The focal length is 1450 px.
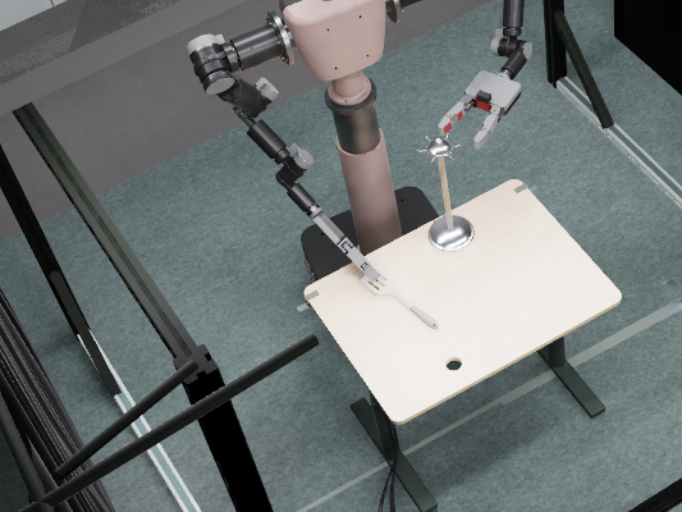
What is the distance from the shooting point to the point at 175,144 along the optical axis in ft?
19.714

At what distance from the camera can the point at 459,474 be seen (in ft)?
15.859

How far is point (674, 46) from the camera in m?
5.615

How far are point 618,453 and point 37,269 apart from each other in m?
2.359

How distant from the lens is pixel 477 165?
5.679 metres

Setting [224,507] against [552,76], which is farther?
[552,76]

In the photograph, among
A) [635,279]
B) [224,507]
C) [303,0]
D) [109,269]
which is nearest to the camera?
[303,0]

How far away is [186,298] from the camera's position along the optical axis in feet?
17.986

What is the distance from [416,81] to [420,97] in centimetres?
10.0

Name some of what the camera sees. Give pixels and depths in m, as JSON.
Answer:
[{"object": "utensil stand", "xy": [462, 233], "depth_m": 4.579}, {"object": "slotted spatula", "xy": [380, 292], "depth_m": 4.490}]

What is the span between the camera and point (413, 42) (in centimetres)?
616.9

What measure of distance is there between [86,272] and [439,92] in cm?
160.1

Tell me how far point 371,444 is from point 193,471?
618mm

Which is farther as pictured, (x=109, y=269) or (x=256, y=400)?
(x=109, y=269)

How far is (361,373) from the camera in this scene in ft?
14.195

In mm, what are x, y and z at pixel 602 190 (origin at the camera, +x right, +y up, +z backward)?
(991, 250, -5506)

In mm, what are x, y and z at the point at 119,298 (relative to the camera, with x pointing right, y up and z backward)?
(-839, -163, -5531)

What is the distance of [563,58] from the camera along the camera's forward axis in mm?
5771
